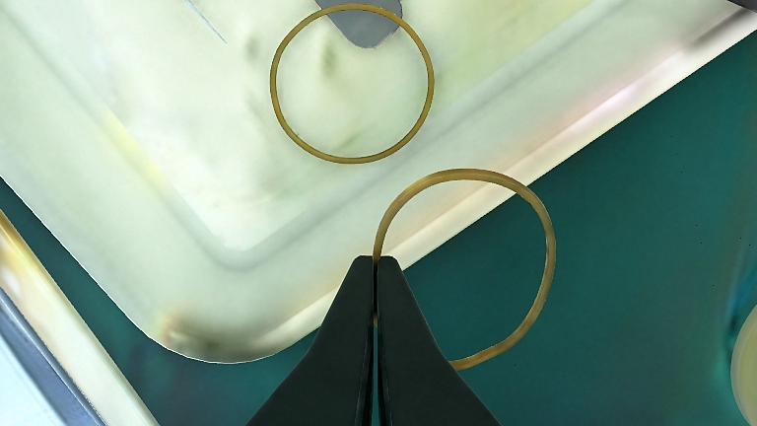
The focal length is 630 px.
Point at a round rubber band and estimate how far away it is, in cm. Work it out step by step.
Location: (316, 14)
Opposite edges: (270, 83), (434, 83)
Size in the image = 434 - 270 = 164 px
Physical size ~ 4.5 cm
Depth = focal length * physical size / size in the image = 630 * 4.5 / 164 = 17.3 cm
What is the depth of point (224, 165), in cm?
18.3
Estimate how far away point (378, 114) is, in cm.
17.9
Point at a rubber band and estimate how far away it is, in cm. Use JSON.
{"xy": [385, 222], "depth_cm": 10.7}
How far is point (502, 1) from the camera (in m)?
0.171
